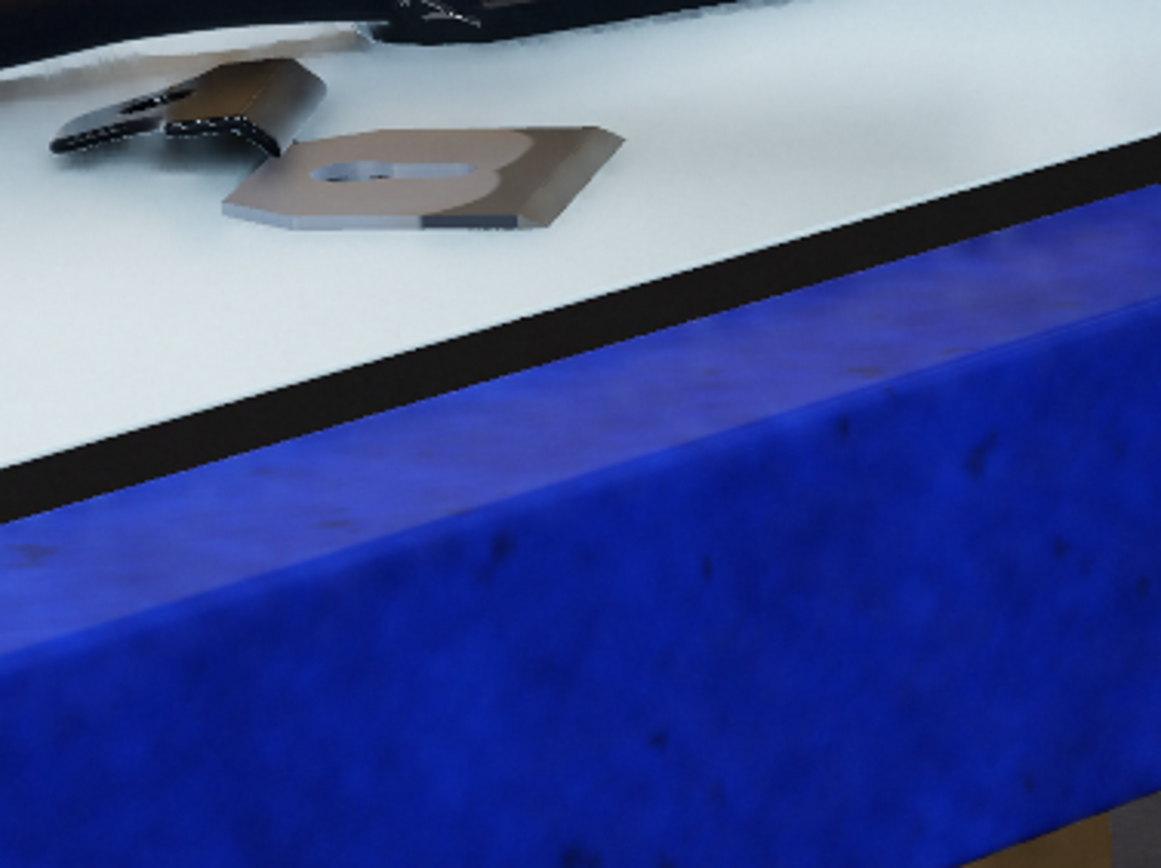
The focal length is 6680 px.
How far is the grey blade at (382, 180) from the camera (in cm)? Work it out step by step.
Real size ≈ 4.2 cm
Opposite edges: (240, 184), (594, 175)
Apparent size = sqrt((594 - 240)^2 + (184 - 175)^2) = 354 px
Depth = focal length * real size / apparent size = 6680 * 4.2 / 354 = 79.3 cm
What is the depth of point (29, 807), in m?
0.643
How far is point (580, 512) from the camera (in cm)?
68.5
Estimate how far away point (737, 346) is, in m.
0.733
